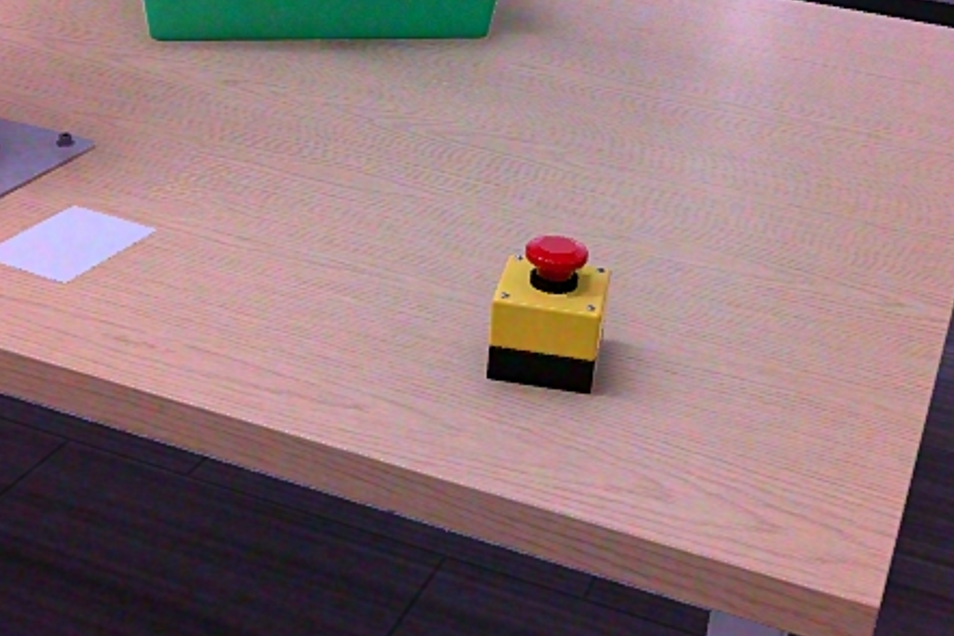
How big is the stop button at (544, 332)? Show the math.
Real size ≈ 9.6 cm
Edges: (537, 387), (559, 236)
Size in pixels = √((559 - 537)² + (387 - 236)²) = 153 px
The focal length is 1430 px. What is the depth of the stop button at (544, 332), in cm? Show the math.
Depth = focal length · real size / size in pixels = 1430 · 9.6 / 153 = 89.7 cm
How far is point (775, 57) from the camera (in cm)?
155.5
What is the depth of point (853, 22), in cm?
170.3
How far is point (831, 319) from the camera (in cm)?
101.9
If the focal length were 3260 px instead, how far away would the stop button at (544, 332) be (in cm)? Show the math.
Depth = focal length · real size / size in pixels = 3260 · 9.6 / 153 = 204.5 cm
